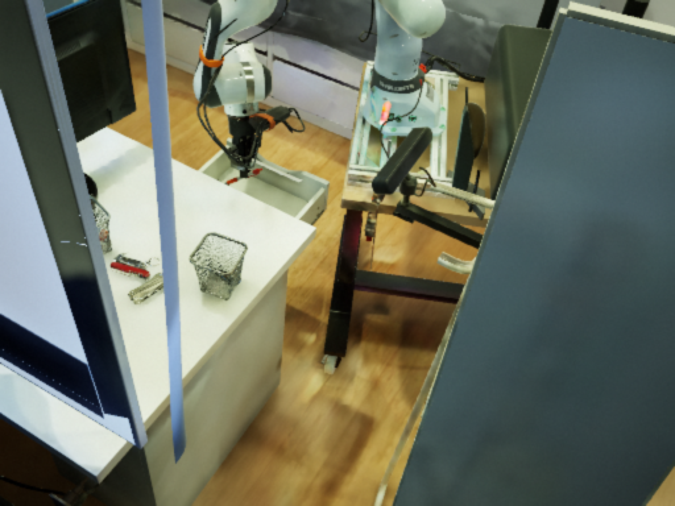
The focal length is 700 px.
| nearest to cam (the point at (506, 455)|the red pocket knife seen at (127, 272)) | point at (506, 455) |
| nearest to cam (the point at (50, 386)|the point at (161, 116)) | point at (161, 116) |
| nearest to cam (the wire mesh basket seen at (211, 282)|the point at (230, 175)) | wire mesh basket seen at (211, 282) |
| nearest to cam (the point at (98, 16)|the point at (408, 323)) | point at (98, 16) |
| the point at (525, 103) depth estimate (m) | 1.67 |
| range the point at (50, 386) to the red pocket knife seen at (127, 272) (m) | 0.53 |
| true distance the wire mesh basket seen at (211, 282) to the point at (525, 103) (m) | 0.85 |
